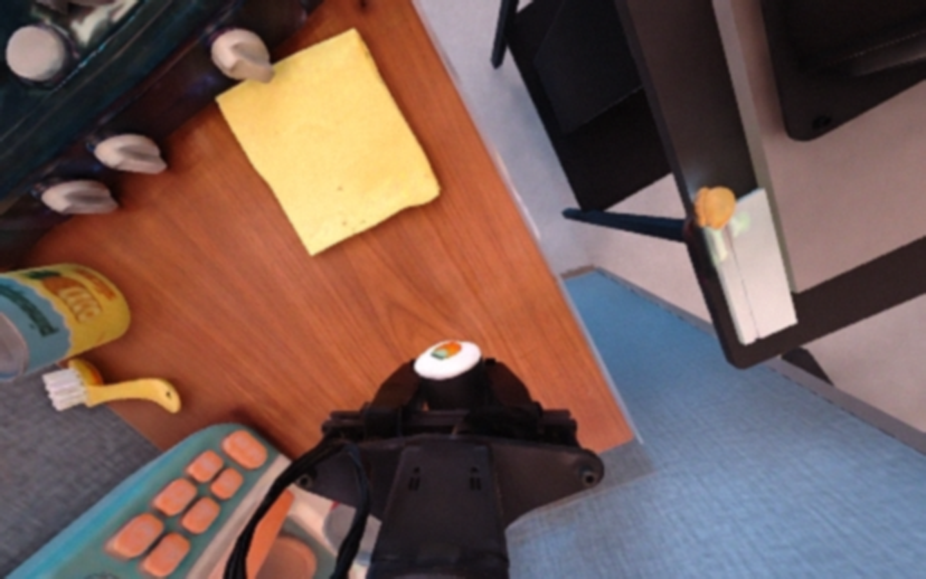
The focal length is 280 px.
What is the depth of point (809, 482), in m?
0.266
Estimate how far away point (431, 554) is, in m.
0.054
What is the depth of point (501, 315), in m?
0.217
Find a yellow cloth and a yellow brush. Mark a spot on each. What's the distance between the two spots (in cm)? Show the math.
Yellow cloth: pixel (301, 129), depth ≈ 16.9 cm
Yellow brush: pixel (69, 384), depth ≈ 21.2 cm
Gap in the image plane ≈ 26.6 cm
Depth gap = 21.2 - 16.9 = 4.3 cm
Total distance = sqrt(gap in the image plane^2 + depth gap^2) = sqrt(26.6^2 + 4.3^2) = 26.9 cm
